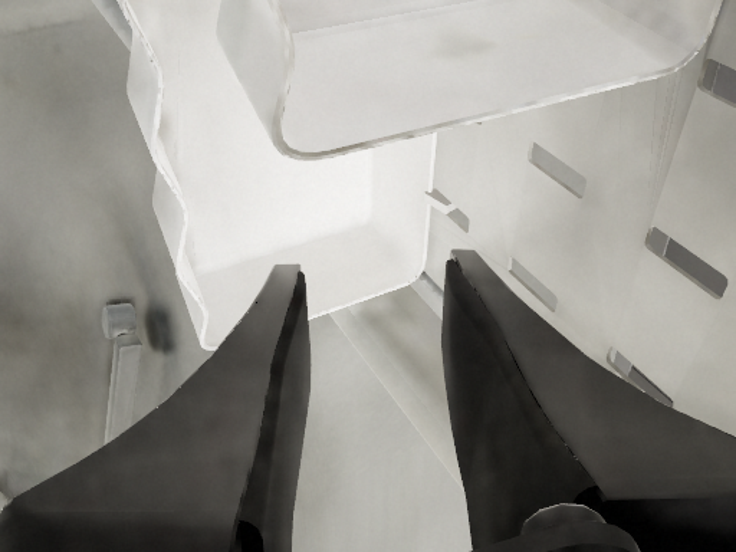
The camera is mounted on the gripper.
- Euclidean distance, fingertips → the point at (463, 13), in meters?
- 0.063 meters
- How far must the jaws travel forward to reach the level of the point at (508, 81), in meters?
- 0.021 meters
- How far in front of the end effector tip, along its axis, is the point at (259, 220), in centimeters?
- 12.9 centimeters
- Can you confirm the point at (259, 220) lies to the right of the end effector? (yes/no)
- no
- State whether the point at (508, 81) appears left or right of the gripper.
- right
